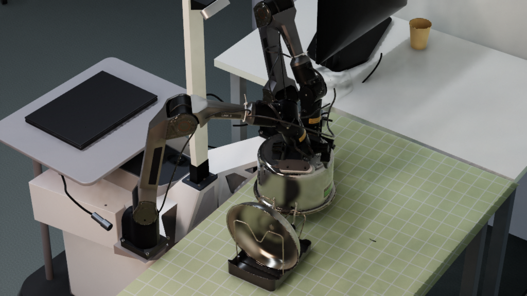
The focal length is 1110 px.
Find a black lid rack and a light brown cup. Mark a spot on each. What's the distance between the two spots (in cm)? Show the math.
Black lid rack: at (246, 273), depth: about 274.3 cm
Light brown cup: at (417, 28), depth: about 367.4 cm
Gap in the image plane: about 90.1 cm
Depth gap = 367.4 - 274.3 = 93.1 cm
Total distance = sqrt(gap in the image plane^2 + depth gap^2) = sqrt(90.1^2 + 93.1^2) = 129.6 cm
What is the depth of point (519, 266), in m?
3.903
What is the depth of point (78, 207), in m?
3.141
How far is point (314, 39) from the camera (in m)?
3.688
